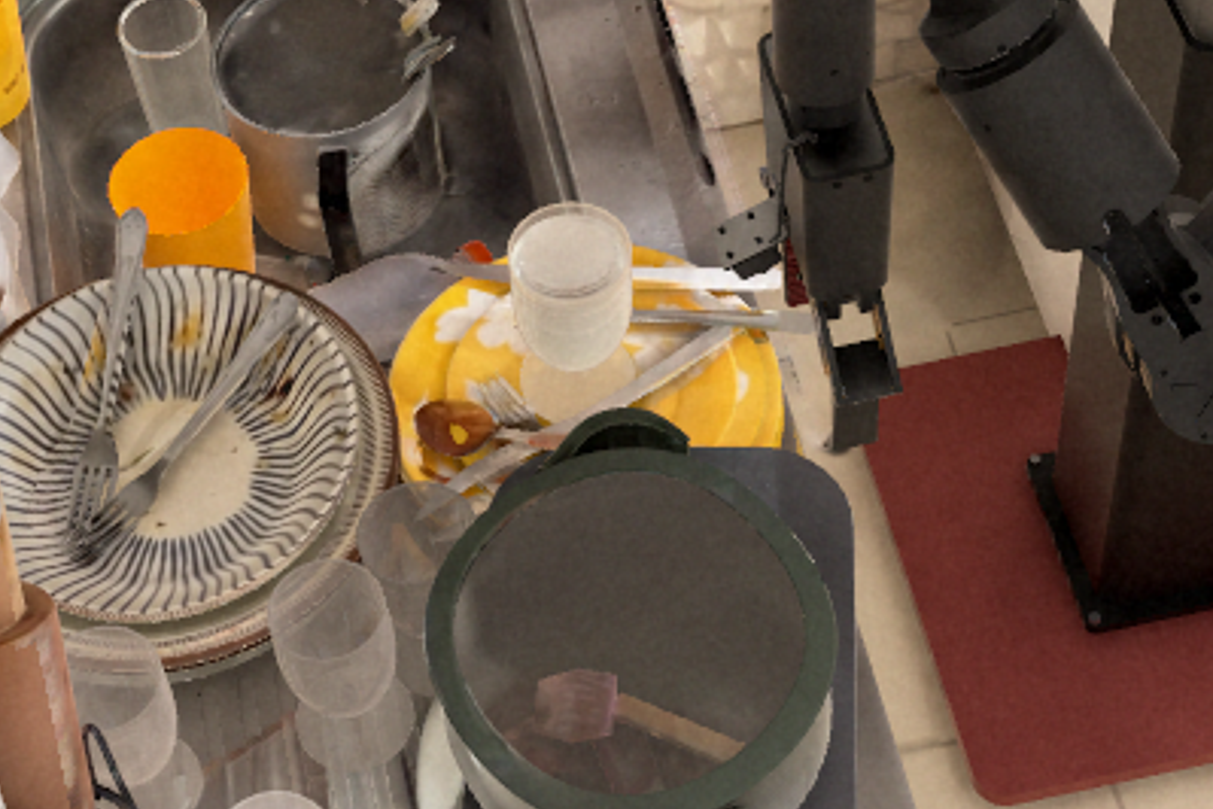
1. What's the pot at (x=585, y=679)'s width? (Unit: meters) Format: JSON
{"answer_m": 0.20}
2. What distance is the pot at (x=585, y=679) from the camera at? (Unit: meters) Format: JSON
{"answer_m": 1.34}
